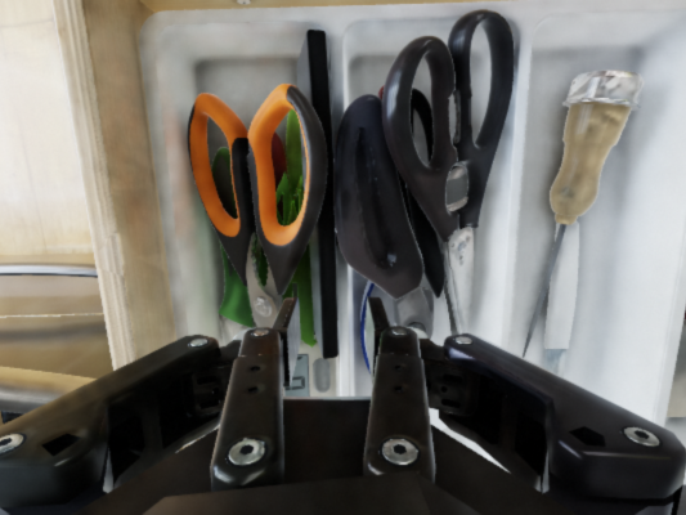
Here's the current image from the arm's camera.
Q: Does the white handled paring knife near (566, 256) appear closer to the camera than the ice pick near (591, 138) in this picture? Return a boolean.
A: False
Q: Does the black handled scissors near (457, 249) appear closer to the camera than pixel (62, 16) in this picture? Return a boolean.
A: False
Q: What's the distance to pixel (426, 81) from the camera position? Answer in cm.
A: 22.8 centimetres.
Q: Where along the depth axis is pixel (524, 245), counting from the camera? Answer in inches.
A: 9.8 inches.
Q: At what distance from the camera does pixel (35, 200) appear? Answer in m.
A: 0.985 metres.
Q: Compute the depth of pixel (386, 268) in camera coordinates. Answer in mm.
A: 199 millimetres.
